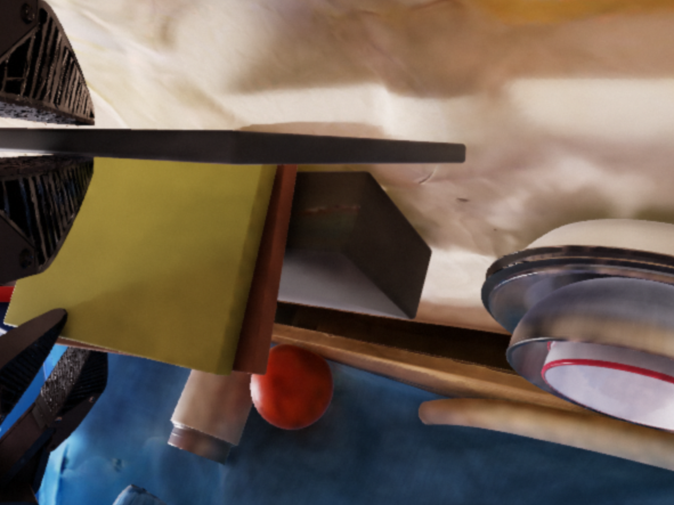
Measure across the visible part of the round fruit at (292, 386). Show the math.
Actual size ~ 6.7 cm
Endpoints: (269, 422), (315, 353)
Apparent size = sqrt((315 - 269)**2 + (422 - 353)**2) = 83 px
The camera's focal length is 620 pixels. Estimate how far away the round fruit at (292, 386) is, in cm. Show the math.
Distance from the camera = focal length * actual size / apparent size = 620 * 6.7 / 83 = 50.0 cm
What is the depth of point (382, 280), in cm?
35.7
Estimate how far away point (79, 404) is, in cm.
42.0
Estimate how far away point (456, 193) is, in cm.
33.5
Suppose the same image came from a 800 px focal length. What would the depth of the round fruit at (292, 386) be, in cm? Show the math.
Distance from the camera = focal length * actual size / apparent size = 800 * 6.7 / 83 = 64.6 cm
